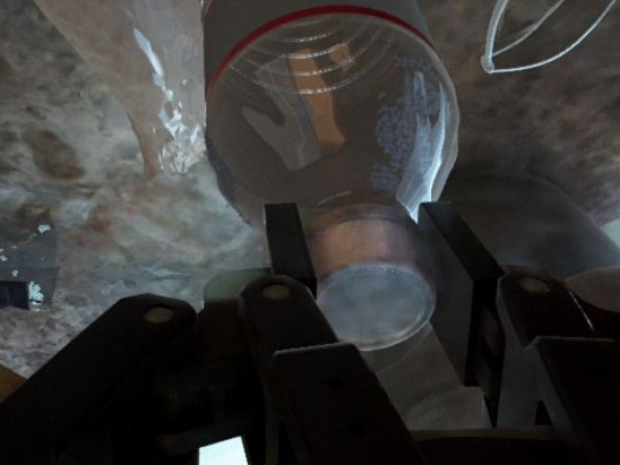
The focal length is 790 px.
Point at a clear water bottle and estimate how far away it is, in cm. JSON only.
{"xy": [278, 46], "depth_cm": 17.7}
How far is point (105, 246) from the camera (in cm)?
53.7
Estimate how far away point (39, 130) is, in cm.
47.7
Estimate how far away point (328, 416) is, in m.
0.089
